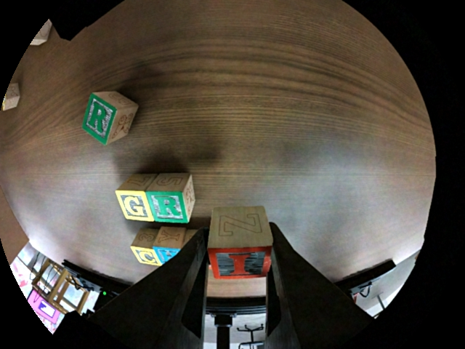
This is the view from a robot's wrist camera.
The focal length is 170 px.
- how do i move the hand so it points straight at the wooden block at pixel [147, 253], left/right and up/down
(Unit: cm) Roughly is fine. Use a full sentence.
- The horizontal and vertical correction to target the wooden block at pixel [147, 253] is 9 cm to the left and 6 cm down.
- If the end effector travels 1.1 cm straight along where it's pointed, does it stop short of the wooden block at pixel [147, 253]?
- yes
